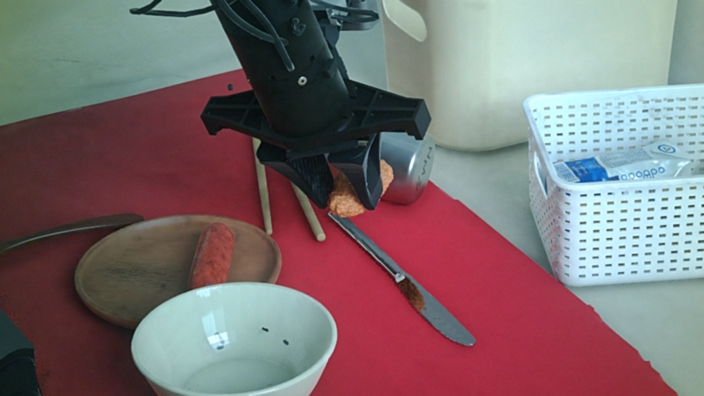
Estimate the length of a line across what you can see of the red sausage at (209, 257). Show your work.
True span ≈ 2.5 cm
Opposite edges: (195, 254), (230, 262)
Span in pixels = √((230 - 195)² + (262 - 254)²) = 36 px
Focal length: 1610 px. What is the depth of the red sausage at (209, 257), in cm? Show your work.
Depth = focal length · true span / span in pixels = 1610 · 2.5 / 36 = 111.8 cm
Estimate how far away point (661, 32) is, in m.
1.353
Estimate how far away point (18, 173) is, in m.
1.331
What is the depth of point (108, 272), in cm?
117.3
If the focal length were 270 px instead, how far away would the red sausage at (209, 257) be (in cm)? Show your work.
Depth = focal length · true span / span in pixels = 270 · 2.5 / 36 = 18.8 cm
